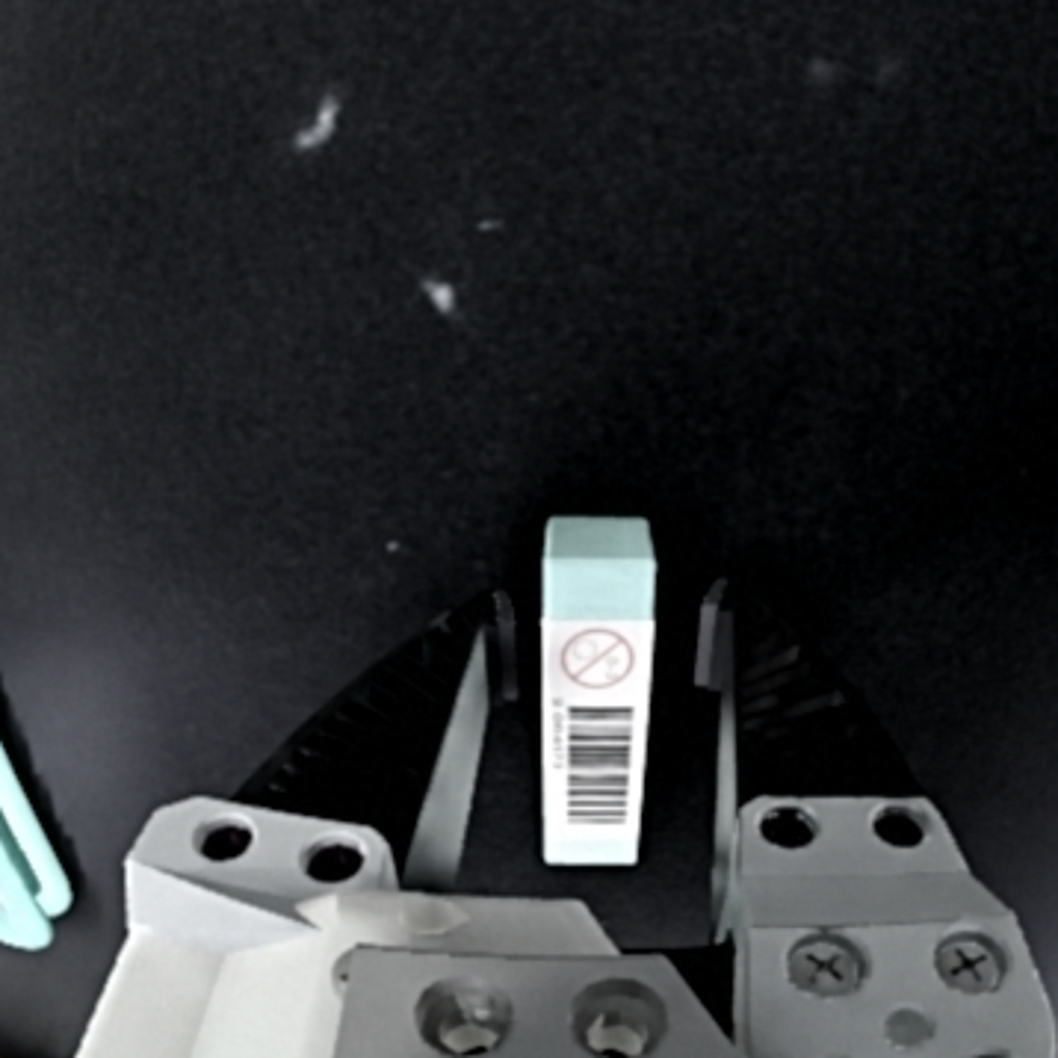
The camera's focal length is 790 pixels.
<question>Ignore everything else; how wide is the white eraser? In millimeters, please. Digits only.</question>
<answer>15</answer>
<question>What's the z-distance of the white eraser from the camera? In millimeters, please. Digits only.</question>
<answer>107</answer>
